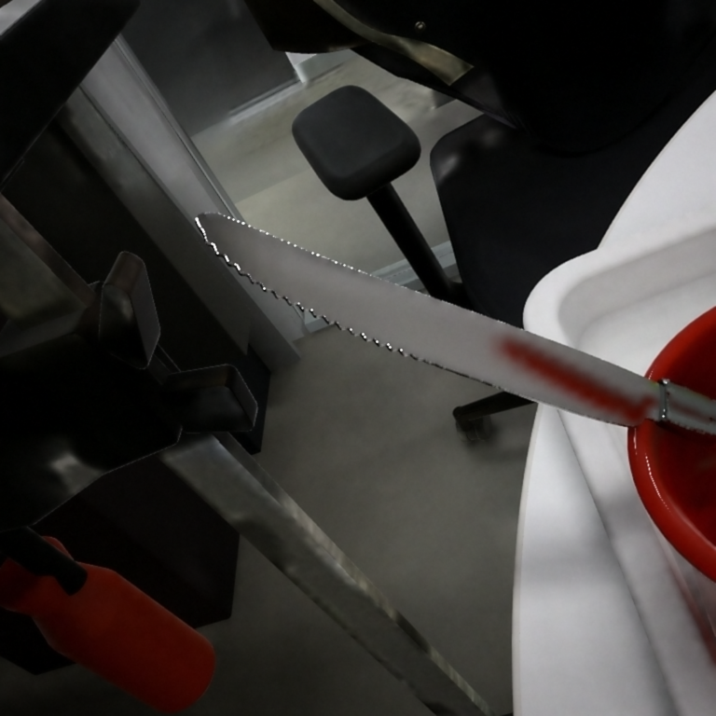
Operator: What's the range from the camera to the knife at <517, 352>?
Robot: ~6.1 inches
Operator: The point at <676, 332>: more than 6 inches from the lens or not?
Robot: yes
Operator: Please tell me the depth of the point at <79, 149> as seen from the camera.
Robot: ~41.8 inches
